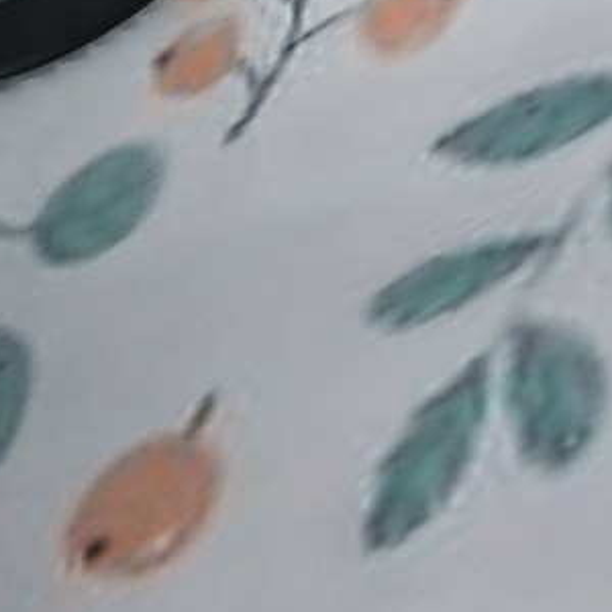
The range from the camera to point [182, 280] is 31 cm.
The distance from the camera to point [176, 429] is 29 cm.
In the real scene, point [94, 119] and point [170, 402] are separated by 7 cm, point to point.
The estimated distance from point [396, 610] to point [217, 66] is 12 cm.
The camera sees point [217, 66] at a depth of 34 cm.
